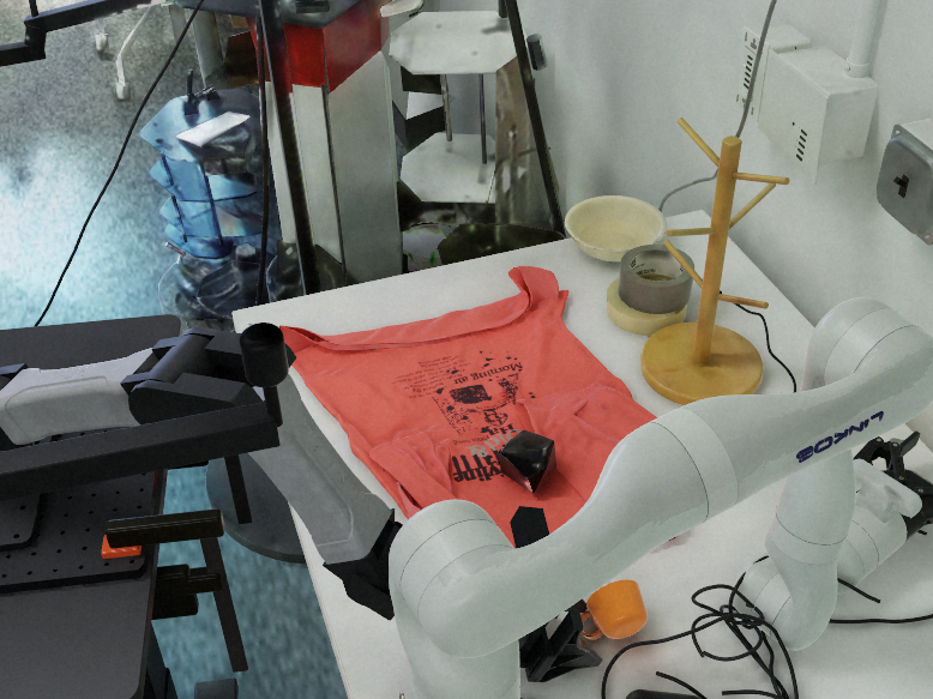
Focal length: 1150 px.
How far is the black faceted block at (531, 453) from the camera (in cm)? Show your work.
True span ≈ 6.5 cm
Edge pixels: (510, 479), (545, 437)
Span in the image = √((545 − 510)² + (479 − 437)²) = 55 px
Distance = focal length × true span ÷ span in the image = 1150 × 6.5 ÷ 55 = 135.9 cm
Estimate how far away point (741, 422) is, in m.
0.92
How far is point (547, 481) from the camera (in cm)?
137.8
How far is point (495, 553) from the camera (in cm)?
85.1
